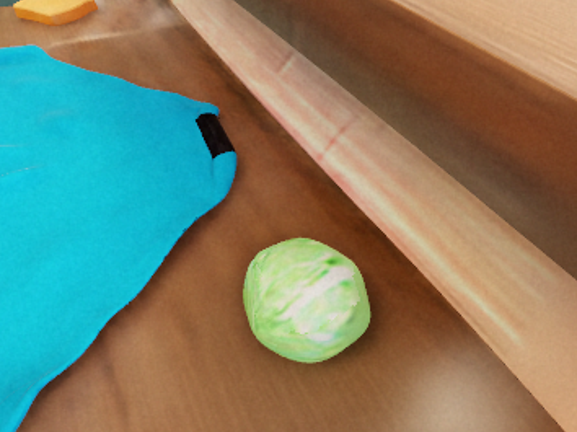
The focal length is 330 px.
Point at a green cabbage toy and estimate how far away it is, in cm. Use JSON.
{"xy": [303, 274], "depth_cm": 14.0}
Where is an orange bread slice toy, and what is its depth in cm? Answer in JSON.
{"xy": [61, 7], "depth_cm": 33.1}
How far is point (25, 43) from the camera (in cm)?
30.4
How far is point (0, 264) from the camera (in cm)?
16.3
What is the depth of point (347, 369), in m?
0.148
